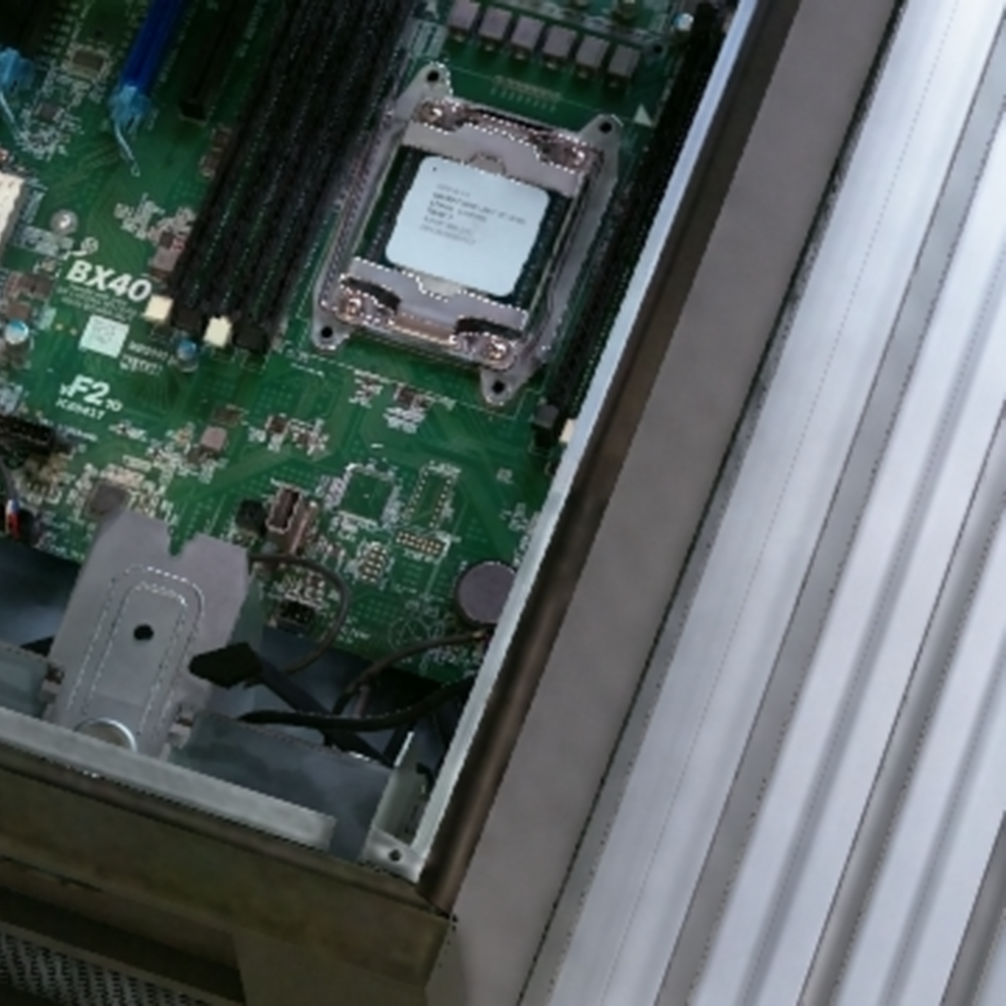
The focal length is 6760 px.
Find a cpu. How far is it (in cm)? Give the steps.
Pixel: (442, 227)
Edges: (402, 201), (533, 255)
Size in pixels = √((533 − 402)² + (255 − 201)²) = 142 px
Actual size ≈ 4.5 cm
Distance = focal length × actual size ÷ size in pixels = 6760 × 4.5 ÷ 142 = 214.2 cm
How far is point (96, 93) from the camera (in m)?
2.13
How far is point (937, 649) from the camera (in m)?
2.06
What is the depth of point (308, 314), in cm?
209.0
